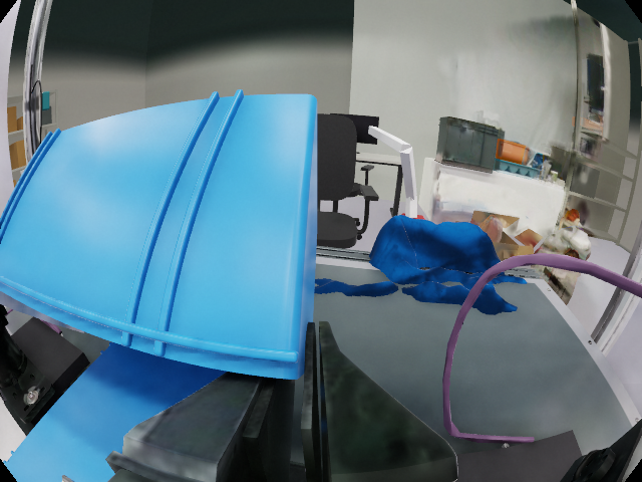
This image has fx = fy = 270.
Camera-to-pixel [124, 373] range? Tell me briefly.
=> Somewhere near 5.7 in.
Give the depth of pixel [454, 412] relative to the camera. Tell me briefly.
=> 9.2 in, roughly.
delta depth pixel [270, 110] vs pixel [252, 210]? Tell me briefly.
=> Pixel [270, 110] sits 0.9 in further back.
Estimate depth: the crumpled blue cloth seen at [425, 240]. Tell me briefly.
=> It's roughly 21.5 in from the lens.
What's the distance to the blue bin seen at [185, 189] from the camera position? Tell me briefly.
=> Its depth is about 3.2 in.
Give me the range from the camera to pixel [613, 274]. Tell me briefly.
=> About 3.2 in.
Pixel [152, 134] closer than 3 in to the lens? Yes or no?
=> no
